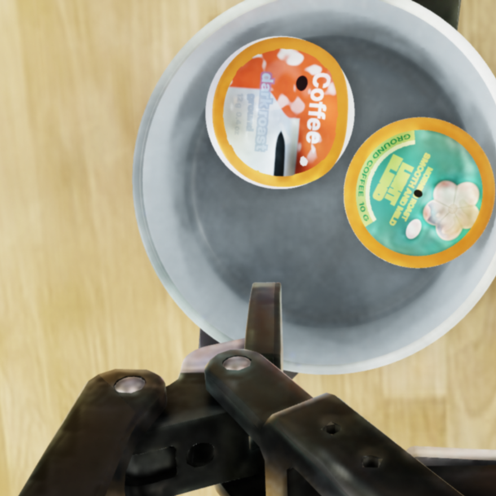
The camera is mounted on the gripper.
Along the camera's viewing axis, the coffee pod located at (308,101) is 22.3 centimeters out.
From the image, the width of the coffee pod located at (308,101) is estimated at 5.1 centimeters.
